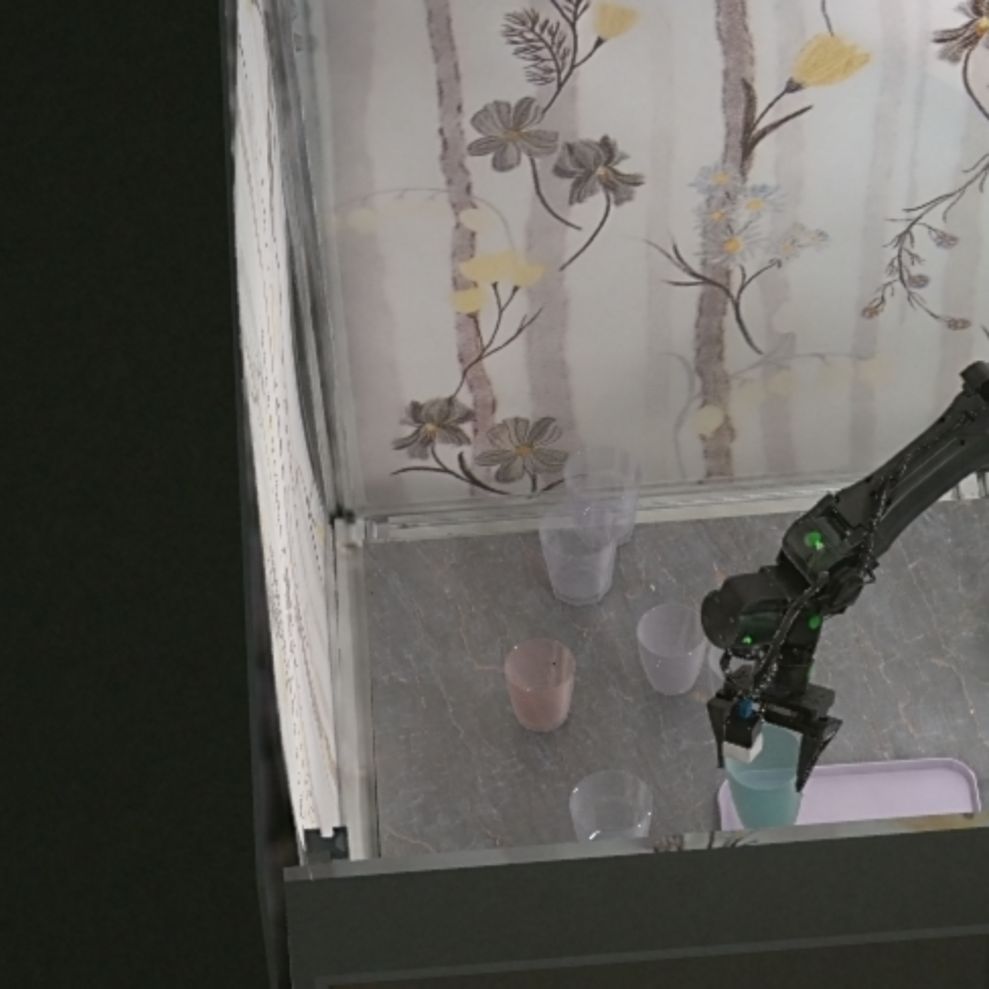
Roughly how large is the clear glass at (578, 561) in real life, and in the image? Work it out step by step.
True span ~ 11.3 cm
Edge pixels: (578, 501), (578, 605)
Span in pixels = 605 - 501 = 104 px
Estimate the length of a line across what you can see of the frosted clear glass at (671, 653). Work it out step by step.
True span ~ 9.6 cm
Edge pixels: (671, 603), (671, 695)
Span in pixels = 695 - 603 = 92 px
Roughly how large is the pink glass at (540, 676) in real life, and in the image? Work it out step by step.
True span ~ 9.8 cm
Edge pixels: (540, 638), (540, 731)
Span in pixels = 731 - 638 = 93 px
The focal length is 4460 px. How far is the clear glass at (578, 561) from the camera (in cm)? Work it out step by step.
Depth = focal length * true span / span in pixels = 4460 * 11.3 / 104 = 484.6 cm
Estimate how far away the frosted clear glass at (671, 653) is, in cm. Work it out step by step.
Depth = focal length * true span / span in pixels = 4460 * 9.6 / 92 = 465.4 cm
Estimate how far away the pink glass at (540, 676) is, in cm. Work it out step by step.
Depth = focal length * true span / span in pixels = 4460 * 9.8 / 93 = 470.0 cm
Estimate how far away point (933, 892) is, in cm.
349.4
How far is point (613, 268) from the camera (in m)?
4.704
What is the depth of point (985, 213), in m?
4.704
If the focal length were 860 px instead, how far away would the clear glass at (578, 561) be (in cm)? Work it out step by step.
Depth = focal length * true span / span in pixels = 860 * 11.3 / 104 = 93.4 cm
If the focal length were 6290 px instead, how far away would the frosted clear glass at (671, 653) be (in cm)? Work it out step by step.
Depth = focal length * true span / span in pixels = 6290 * 9.6 / 92 = 656.3 cm
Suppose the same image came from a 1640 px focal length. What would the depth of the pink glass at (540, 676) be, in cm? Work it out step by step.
Depth = focal length * true span / span in pixels = 1640 * 9.8 / 93 = 172.8 cm
